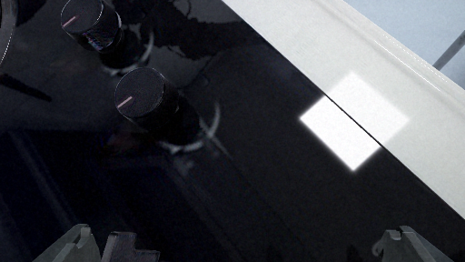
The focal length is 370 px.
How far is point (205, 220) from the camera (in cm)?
24.8
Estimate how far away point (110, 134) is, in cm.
28.9
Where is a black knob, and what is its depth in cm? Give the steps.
Position in the image: (136, 93)
Opposite edges: (122, 77), (171, 120)
Size in pixels = √((171 - 122)² + (120 - 77)²) = 65 px
Actual size ≈ 4.5 cm
Depth = focal length × actual size / size in pixels = 370 × 4.5 / 65 = 25.6 cm
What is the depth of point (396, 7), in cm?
111.8
